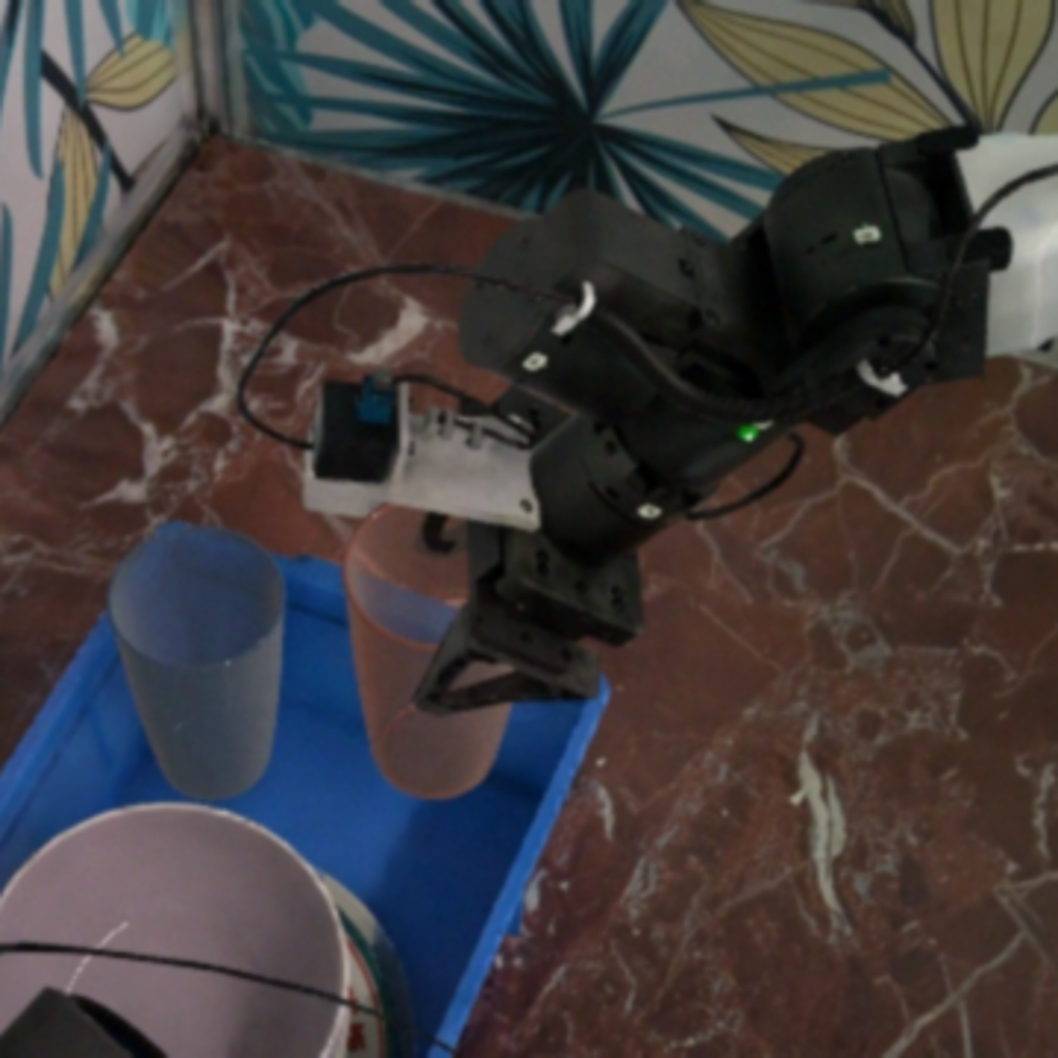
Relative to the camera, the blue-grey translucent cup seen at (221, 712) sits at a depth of 35.7 in.
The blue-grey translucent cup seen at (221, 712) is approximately 3.0 in in width.
